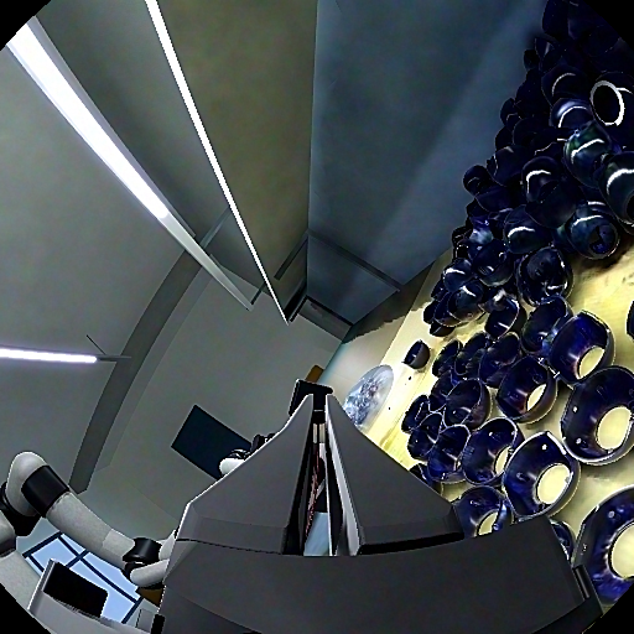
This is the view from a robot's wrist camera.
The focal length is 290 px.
Please report the distance between the fingertips and the dark blue shell seen at column 524, row 384. (in millimetres)

239

